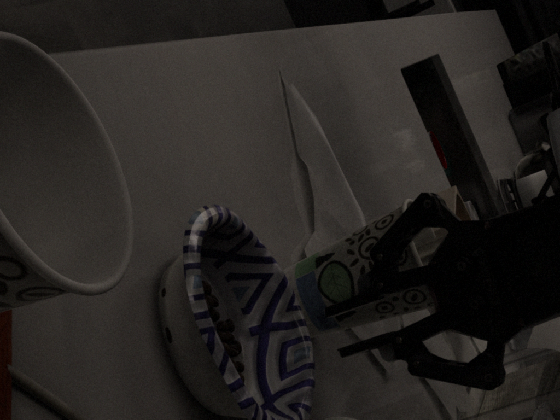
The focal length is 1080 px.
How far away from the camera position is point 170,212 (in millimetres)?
701

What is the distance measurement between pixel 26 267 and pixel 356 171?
907 mm

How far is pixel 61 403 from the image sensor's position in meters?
0.49

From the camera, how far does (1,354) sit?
464 millimetres

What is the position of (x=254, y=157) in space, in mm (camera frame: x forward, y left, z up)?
(898, 22, 44)

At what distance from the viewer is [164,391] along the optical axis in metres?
0.60

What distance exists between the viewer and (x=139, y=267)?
2.065 ft

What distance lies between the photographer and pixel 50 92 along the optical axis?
0.37 meters

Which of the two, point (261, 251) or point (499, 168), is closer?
point (261, 251)

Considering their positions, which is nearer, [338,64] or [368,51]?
[338,64]

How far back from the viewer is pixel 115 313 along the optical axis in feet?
1.91

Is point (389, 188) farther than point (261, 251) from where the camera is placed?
Yes

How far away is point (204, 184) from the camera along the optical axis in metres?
0.77

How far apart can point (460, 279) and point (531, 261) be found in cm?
5.6

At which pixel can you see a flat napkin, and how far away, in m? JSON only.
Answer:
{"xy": [318, 157], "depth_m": 1.044}

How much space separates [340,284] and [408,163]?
72.0 centimetres

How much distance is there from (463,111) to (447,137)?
66 millimetres

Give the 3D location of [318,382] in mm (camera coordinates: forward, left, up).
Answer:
(831, -30, -133)
